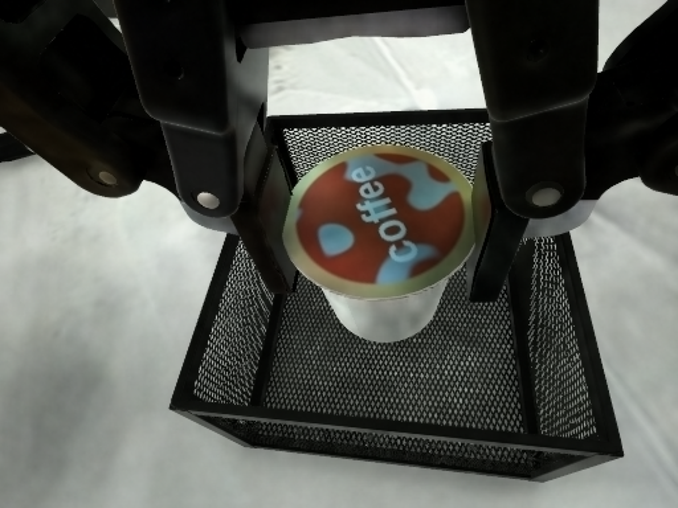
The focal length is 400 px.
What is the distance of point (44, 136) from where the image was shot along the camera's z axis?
6.7 cm

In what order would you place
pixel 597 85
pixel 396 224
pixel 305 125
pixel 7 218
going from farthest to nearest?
pixel 7 218, pixel 305 125, pixel 396 224, pixel 597 85

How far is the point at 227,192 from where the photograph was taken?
73 mm

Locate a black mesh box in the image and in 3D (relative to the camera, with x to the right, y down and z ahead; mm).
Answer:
(517, 281), at (70, 11, 157)

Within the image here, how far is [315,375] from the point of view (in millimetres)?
151

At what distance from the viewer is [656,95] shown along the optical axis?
6.1 cm

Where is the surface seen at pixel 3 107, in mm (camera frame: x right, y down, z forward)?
(-52, -23, 62)

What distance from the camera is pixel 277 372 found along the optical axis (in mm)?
154

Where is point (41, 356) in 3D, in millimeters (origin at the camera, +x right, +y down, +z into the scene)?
(-130, 45, 174)

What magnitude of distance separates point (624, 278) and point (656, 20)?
0.408 ft

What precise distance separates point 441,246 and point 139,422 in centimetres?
13.4

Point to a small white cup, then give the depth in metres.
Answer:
[374,250], 0.095 metres

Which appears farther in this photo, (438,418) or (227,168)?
(438,418)

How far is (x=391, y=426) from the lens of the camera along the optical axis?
0.087 m

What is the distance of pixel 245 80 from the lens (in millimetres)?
62

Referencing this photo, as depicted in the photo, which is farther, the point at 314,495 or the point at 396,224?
the point at 314,495

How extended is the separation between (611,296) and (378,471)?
0.111 metres

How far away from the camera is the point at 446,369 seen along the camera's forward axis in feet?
0.479

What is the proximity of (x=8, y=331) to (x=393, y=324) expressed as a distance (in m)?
0.182
